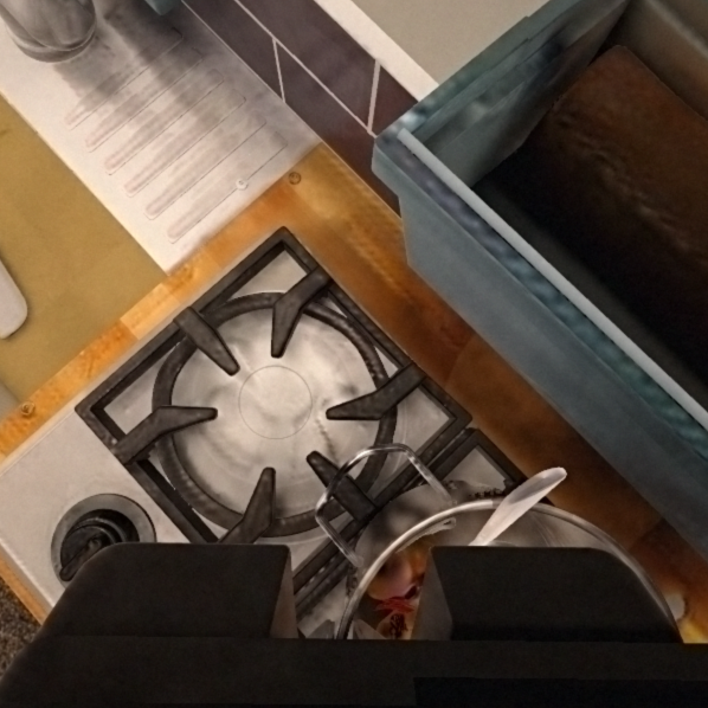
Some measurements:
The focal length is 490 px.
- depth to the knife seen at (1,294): 355 mm
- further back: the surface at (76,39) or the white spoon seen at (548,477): the surface at (76,39)
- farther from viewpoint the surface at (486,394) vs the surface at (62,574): the surface at (486,394)
